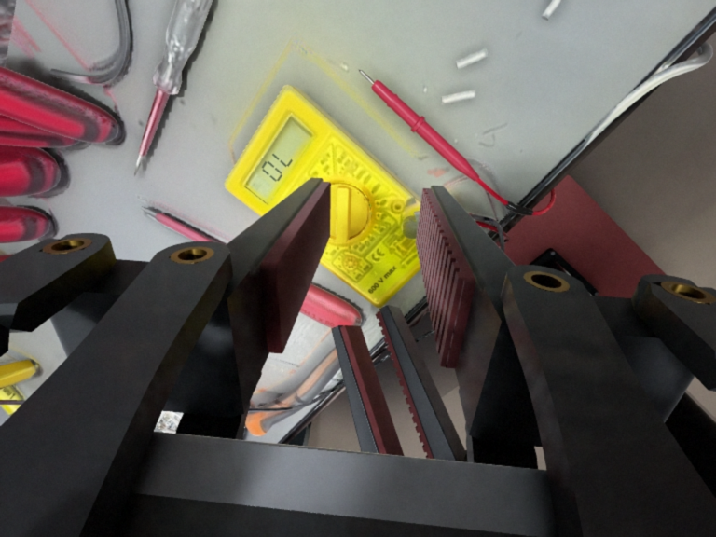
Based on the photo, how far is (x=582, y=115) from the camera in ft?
0.621

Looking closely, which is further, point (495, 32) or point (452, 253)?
point (495, 32)

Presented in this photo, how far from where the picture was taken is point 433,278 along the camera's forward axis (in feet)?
0.283

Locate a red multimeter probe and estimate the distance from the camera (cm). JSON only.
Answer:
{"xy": [442, 147], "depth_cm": 19.6}

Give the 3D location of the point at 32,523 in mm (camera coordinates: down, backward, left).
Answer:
(14, -19, 18)

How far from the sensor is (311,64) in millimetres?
190

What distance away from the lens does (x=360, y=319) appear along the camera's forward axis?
245 millimetres

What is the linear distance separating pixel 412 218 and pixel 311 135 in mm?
72

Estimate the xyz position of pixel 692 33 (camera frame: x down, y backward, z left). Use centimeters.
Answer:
(-13.2, -19.2, -18.8)

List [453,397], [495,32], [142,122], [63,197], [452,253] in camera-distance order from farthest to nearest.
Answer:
[453,397], [63,197], [142,122], [495,32], [452,253]

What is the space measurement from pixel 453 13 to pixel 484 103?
0.153ft

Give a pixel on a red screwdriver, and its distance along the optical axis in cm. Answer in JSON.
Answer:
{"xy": [19, 224], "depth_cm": 22.5}

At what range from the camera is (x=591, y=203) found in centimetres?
81.7

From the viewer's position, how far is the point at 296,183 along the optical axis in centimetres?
19.8

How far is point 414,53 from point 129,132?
0.180 m

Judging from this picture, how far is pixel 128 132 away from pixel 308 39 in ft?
0.420

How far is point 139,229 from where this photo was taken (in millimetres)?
246

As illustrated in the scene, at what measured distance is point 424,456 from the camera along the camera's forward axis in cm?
134.1

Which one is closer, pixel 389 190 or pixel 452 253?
pixel 452 253
